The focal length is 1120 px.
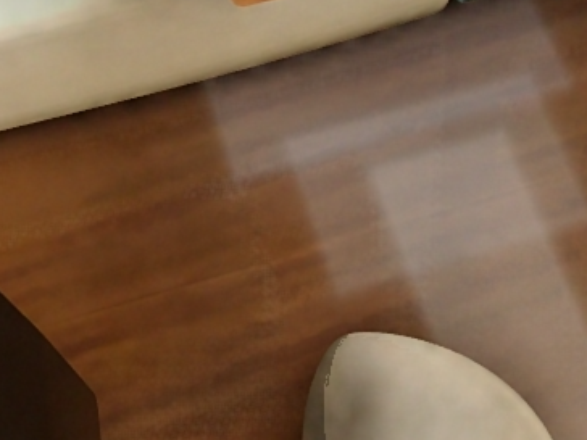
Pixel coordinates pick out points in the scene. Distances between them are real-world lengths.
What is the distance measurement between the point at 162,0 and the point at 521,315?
0.184 ft

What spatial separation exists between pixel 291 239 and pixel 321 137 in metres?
0.01

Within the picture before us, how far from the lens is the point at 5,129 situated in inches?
5.80

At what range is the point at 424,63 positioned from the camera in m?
0.15

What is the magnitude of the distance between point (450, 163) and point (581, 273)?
22 mm

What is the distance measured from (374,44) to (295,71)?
0.01 m

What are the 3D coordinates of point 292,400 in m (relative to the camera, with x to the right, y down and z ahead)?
(0.000, 0.021, 0.131)

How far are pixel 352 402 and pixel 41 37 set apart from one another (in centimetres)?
5.4

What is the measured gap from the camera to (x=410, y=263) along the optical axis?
13.7cm

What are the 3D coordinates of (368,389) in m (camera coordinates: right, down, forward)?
(0.007, 0.017, 0.109)

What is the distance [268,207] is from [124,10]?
30mm

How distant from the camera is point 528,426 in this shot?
0.11 meters

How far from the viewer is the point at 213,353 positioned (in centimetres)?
13.3

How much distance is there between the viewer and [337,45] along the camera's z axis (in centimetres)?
15.1

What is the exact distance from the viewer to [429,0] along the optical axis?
144 millimetres

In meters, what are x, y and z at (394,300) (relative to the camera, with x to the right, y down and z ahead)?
(0.012, 0.010, 0.135)

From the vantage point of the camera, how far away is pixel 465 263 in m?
0.14

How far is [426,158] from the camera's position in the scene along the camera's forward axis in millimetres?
143
